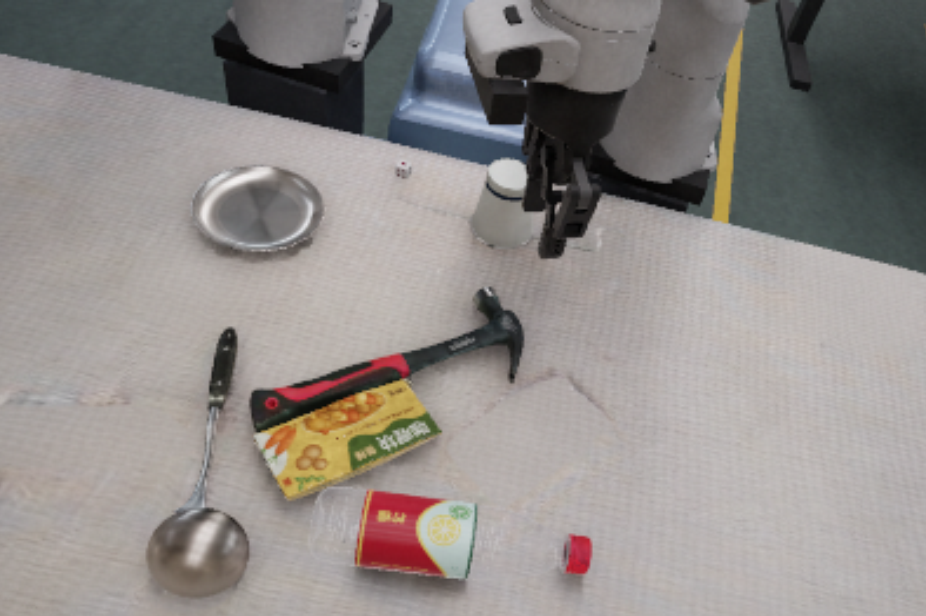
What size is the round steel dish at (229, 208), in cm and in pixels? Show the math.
Real span: about 13.8 cm
Edge pixels: (190, 208), (323, 208)
Apparent span = 323 - 190 = 133 px
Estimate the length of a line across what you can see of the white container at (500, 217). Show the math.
Real span: about 9.9 cm
Edge pixels: (491, 162), (505, 248)
Apparent span = sqrt((505 - 491)^2 + (248 - 162)^2) = 87 px
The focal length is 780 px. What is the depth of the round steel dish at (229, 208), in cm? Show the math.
Depth = focal length * real span / apparent span = 780 * 13.8 / 133 = 80.9 cm
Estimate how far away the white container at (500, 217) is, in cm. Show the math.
Depth = focal length * real span / apparent span = 780 * 9.9 / 87 = 88.8 cm
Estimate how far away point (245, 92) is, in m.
1.050
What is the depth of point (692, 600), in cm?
68.9
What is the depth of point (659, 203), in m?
1.033
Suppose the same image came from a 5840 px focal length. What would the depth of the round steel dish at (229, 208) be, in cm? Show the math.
Depth = focal length * real span / apparent span = 5840 * 13.8 / 133 = 606.0 cm
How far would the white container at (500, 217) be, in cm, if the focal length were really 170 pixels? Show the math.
Depth = focal length * real span / apparent span = 170 * 9.9 / 87 = 19.3 cm
